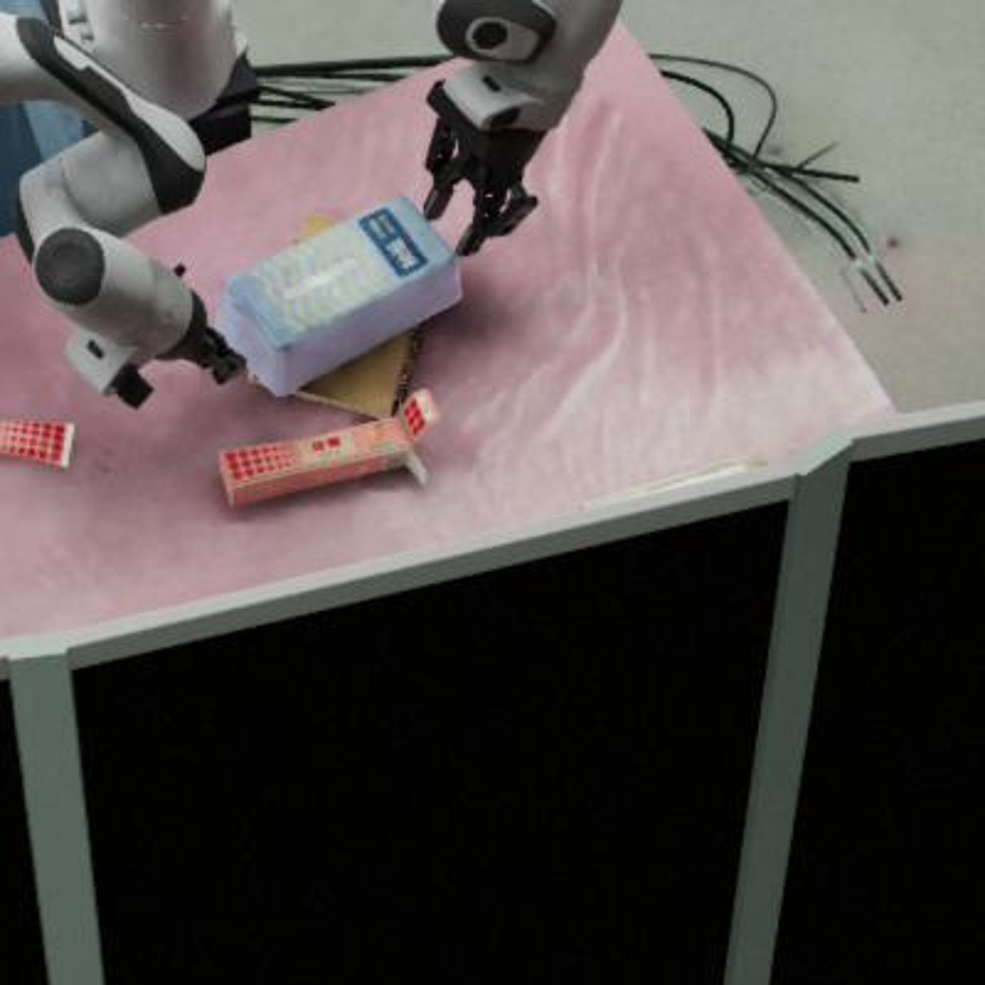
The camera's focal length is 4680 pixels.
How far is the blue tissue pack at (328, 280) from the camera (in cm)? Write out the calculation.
True span: about 12.4 cm
Edges: (306, 238), (366, 349)
Span in the image = sqrt((366 - 306)^2 + (349 - 238)^2) = 126 px
Depth = focal length * true span / span in the image = 4680 * 12.4 / 126 = 460.6 cm
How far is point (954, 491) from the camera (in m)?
3.40
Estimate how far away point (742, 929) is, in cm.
386.7
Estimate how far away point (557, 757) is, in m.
3.55
